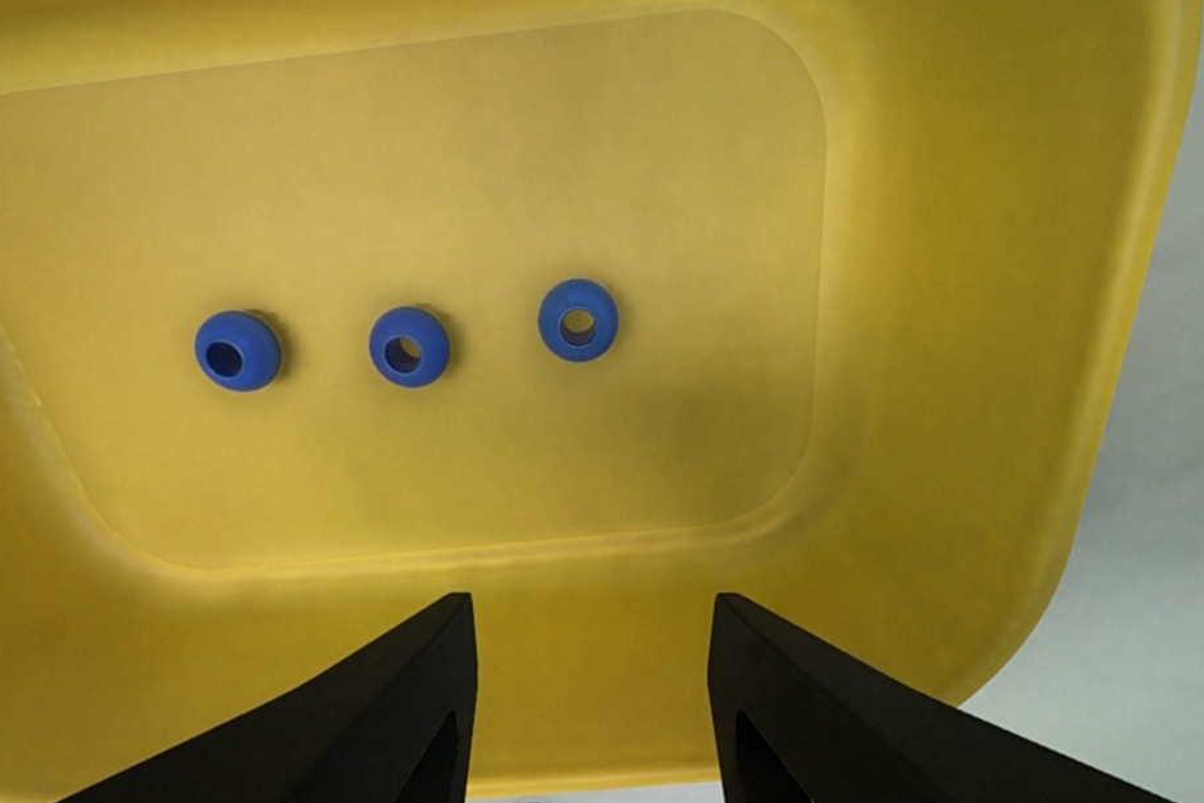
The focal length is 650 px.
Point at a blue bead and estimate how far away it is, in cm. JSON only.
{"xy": [391, 349], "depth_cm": 15.1}
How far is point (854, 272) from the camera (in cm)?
15.1
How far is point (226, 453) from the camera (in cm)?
17.3
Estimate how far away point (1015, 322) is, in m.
0.107
